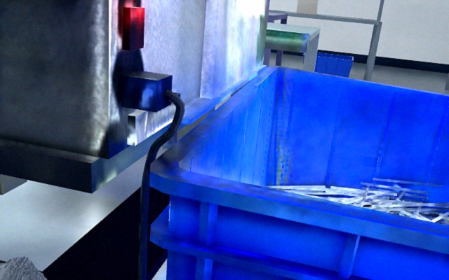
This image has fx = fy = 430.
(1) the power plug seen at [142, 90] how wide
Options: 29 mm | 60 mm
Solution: 29 mm
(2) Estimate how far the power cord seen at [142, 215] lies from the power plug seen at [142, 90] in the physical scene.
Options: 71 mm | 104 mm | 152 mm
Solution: 104 mm
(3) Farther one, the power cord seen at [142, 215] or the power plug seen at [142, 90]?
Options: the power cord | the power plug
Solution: the power cord
